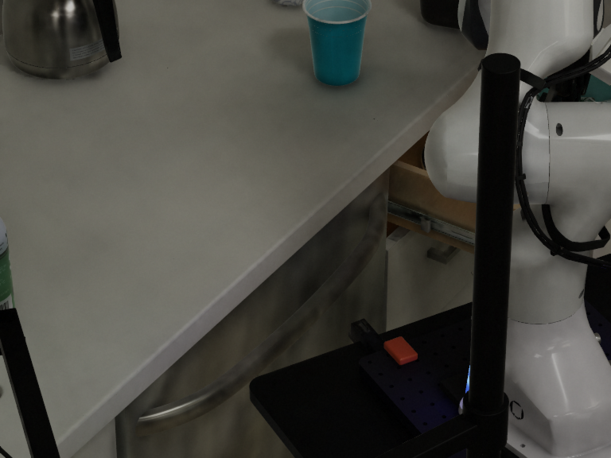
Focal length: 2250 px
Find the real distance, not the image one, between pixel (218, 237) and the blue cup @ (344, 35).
0.39 m
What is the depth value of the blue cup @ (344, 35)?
3.08 m
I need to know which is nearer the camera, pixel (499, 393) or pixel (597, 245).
pixel (499, 393)
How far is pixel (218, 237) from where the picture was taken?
2.87 m
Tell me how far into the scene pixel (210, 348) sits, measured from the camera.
2.80 m
